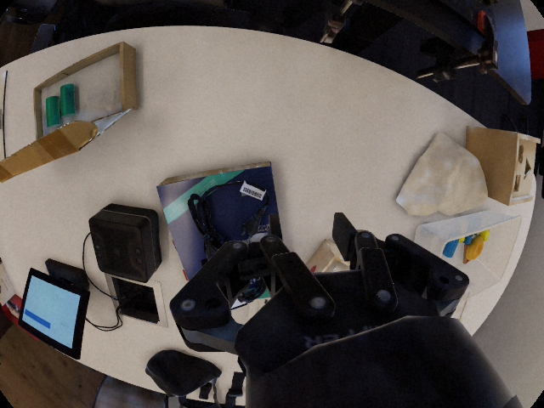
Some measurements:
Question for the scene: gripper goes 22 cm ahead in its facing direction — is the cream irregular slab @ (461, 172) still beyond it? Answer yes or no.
no
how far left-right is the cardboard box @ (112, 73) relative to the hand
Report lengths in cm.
30.0 cm left
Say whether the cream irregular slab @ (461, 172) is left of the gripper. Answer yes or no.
no
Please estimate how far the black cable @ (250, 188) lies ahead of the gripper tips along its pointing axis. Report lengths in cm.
12.8 cm
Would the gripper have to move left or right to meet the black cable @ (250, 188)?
left
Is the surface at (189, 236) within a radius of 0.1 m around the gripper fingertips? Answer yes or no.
no
